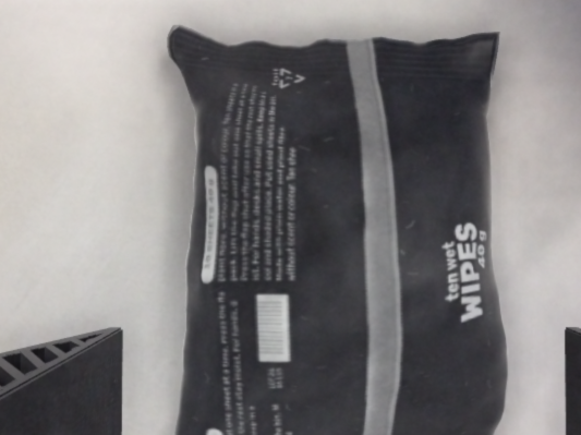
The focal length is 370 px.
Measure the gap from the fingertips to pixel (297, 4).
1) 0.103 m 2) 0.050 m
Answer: 1
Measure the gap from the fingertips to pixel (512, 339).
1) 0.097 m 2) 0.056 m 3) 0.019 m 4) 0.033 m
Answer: 2
